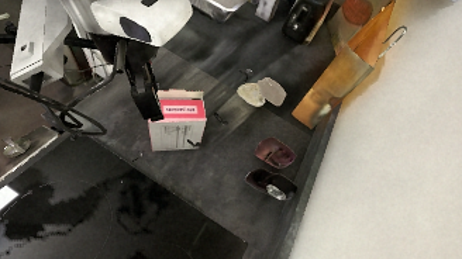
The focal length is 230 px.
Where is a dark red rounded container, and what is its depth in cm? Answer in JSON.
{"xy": [272, 148], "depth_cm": 61.2}
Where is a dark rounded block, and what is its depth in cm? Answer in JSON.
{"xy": [258, 179], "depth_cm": 57.4}
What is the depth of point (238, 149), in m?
0.67
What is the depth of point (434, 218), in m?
0.22
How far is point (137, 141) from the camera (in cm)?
60.7
